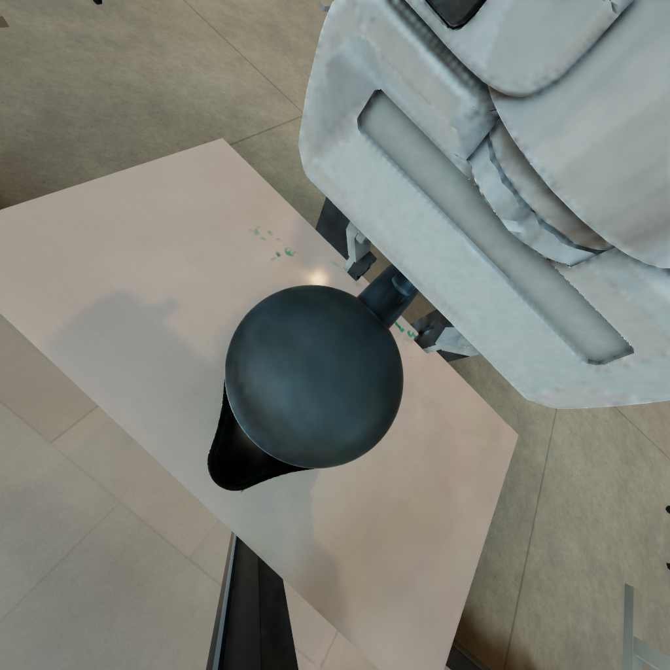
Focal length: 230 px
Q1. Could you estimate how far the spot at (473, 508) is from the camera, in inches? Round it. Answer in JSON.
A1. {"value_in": 14}

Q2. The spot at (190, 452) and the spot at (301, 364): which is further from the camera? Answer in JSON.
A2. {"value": "spot at (190, 452)"}

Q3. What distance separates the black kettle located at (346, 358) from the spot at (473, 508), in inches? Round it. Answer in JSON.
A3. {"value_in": 16}

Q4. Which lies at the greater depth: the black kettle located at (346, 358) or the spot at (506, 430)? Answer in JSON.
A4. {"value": "spot at (506, 430)"}

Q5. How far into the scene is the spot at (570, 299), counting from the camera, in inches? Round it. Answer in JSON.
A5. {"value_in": 4}

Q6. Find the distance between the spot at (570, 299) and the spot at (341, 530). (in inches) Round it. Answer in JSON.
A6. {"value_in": 14}

